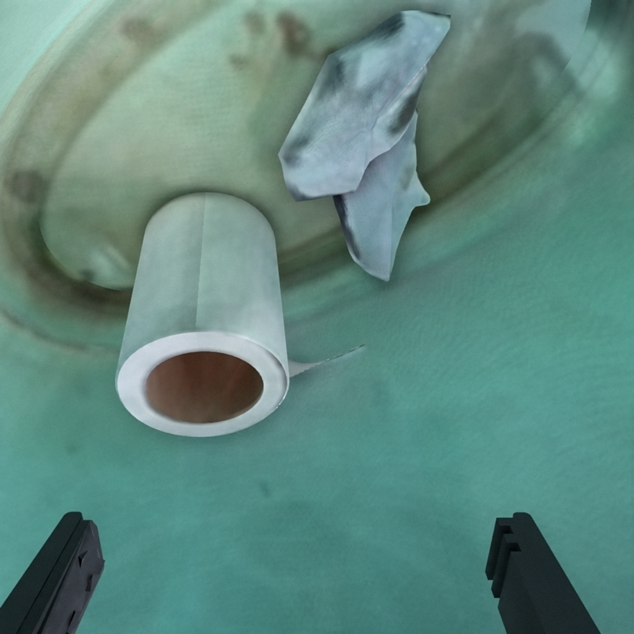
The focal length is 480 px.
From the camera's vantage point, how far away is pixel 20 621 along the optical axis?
0.078 metres

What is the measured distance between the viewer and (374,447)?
0.228 meters

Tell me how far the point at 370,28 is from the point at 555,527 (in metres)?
0.213

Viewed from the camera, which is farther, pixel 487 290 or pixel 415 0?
pixel 487 290

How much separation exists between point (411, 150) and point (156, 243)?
0.418 feet

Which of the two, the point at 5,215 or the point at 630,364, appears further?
the point at 5,215

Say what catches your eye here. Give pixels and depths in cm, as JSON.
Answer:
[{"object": "crumpled white paper", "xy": [359, 85], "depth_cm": 18.6}, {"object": "white paper roll", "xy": [229, 325], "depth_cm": 17.8}]

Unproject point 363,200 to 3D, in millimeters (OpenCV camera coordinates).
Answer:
(22, -56, 229)

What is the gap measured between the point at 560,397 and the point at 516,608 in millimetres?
130

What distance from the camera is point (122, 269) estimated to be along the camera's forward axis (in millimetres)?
273

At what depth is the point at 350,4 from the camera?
0.196 m

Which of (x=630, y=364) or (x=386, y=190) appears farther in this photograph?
(x=386, y=190)

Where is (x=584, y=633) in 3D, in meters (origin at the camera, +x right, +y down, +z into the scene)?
(0.043, 0.050, 0.076)

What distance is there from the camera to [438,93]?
227 mm

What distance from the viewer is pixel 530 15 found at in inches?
8.19

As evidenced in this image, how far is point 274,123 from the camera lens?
22.6 centimetres

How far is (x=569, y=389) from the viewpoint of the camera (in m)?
0.198

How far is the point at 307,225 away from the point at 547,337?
0.135 metres
